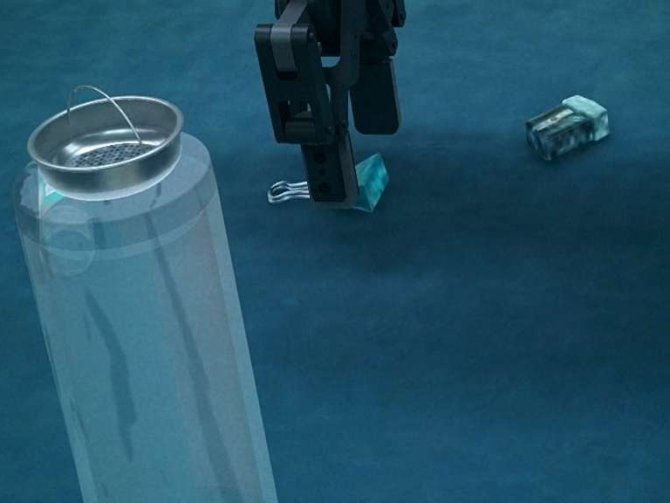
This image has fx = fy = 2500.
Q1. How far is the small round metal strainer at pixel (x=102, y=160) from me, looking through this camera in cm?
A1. about 82.7cm

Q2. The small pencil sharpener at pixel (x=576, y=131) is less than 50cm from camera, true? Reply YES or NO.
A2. NO

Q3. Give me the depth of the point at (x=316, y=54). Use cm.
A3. about 108.4cm

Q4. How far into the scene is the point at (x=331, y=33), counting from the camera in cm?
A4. about 111.0cm

